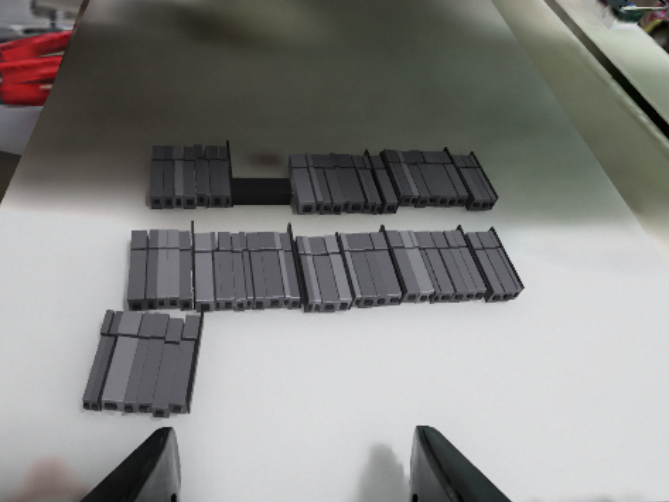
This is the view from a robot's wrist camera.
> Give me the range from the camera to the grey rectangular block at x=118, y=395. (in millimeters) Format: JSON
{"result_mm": 104}
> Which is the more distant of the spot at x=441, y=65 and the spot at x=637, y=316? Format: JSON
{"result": "spot at x=441, y=65"}
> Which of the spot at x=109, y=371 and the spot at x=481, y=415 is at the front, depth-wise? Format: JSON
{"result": "spot at x=109, y=371"}
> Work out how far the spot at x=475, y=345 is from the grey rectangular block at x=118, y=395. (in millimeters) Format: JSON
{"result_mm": 92}
